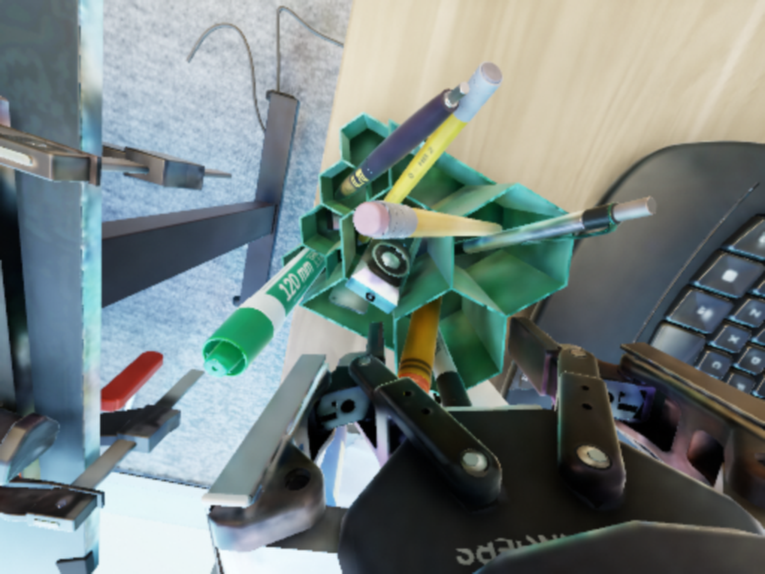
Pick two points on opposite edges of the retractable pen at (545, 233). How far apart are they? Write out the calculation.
Actual size: about 9.7 cm
Endpoints: (460, 255), (655, 206)
Apparent size = sqrt((655 - 460)^2 + (255 - 206)^2) = 201 px
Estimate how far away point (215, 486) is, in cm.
6.5
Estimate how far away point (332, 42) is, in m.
0.812
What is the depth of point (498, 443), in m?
0.082
